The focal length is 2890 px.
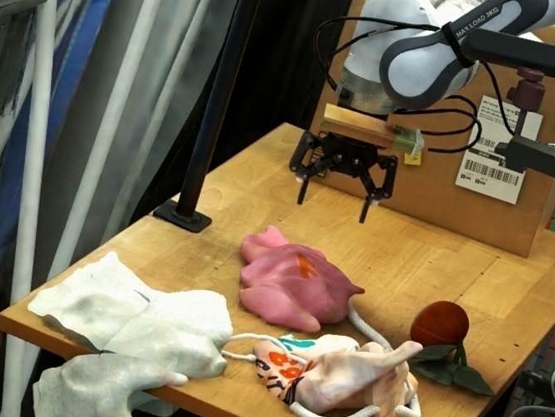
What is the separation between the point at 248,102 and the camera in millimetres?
5067

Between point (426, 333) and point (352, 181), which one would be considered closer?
point (426, 333)

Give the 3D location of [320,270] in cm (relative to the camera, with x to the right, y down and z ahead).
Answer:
(6.1, 8.8, 414.2)

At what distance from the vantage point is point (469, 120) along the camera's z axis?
4.573m

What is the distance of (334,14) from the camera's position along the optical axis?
5.006m

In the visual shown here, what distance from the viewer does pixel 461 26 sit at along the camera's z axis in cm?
390.5

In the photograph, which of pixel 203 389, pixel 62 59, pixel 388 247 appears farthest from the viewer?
pixel 62 59

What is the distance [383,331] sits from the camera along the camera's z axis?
413.9cm

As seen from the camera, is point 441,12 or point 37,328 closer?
point 37,328

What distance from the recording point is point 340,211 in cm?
456.2

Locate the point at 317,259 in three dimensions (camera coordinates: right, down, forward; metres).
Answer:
(0.058, 0.073, 4.160)

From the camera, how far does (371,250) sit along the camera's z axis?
4440 millimetres

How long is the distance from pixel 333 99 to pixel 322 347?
2.713 feet

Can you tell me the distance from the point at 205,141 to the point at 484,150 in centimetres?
53.3

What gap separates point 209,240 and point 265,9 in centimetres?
84.3

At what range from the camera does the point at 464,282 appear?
4434 mm

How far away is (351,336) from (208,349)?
0.363 metres
